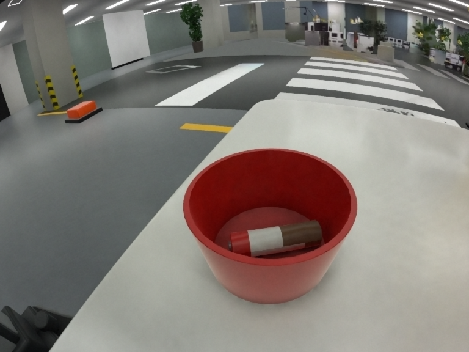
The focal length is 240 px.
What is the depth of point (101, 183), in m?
1.443
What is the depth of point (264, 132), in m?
0.260
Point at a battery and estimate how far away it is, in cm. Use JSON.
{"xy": [294, 240], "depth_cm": 11.7}
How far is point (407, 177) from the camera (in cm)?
17.1
